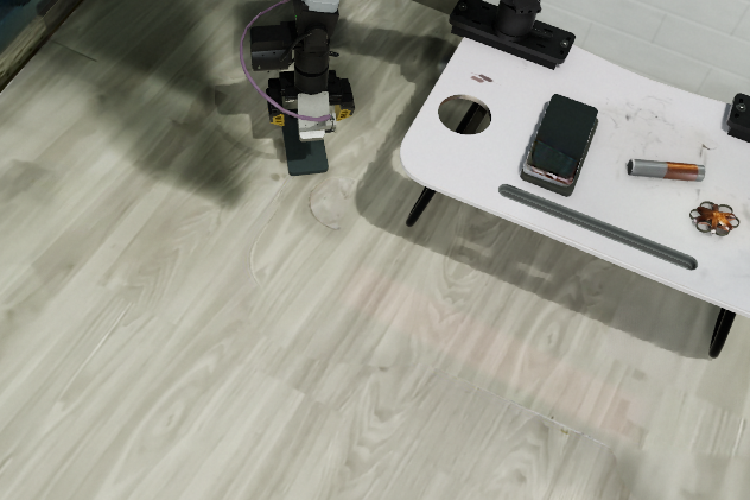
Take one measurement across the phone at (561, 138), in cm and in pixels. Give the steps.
Real size ≈ 7.2 cm
Opposite edges: (537, 129), (584, 147)
Size in pixels = √((584 − 537)² + (147 − 129)²) = 50 px
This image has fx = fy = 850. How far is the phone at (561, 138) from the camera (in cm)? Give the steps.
Distance = focal length × real size / size in pixels = 850 × 7.2 / 50 = 122.4 cm
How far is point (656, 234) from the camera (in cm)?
119.5
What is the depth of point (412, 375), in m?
1.324
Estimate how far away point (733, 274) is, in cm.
116.3
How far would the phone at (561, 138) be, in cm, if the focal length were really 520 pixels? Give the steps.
Distance = focal length × real size / size in pixels = 520 × 7.2 / 50 = 74.9 cm
